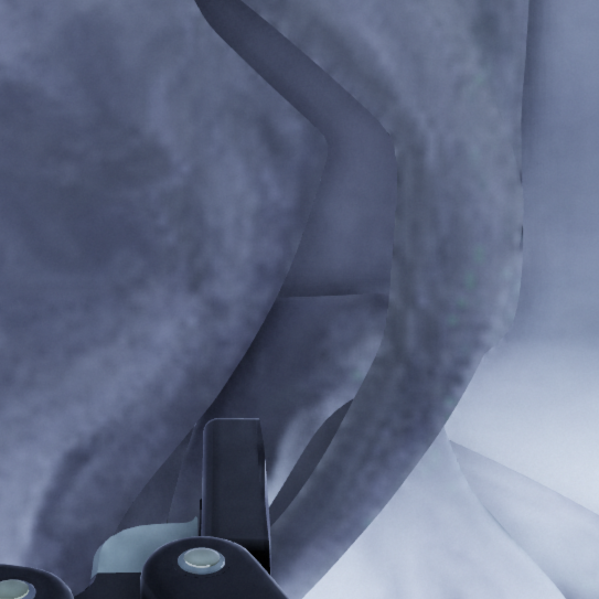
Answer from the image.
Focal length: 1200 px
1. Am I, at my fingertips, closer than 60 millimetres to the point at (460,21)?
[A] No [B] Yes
A
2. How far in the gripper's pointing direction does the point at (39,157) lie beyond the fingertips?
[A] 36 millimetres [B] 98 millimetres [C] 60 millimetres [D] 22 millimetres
C
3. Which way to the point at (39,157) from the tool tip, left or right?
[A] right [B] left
B
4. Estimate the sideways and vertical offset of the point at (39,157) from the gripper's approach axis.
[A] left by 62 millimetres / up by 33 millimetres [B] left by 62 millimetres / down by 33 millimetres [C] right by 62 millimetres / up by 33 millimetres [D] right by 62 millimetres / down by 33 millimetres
A
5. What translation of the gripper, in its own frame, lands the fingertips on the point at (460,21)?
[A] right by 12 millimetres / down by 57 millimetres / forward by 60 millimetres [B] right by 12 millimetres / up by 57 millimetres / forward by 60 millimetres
B
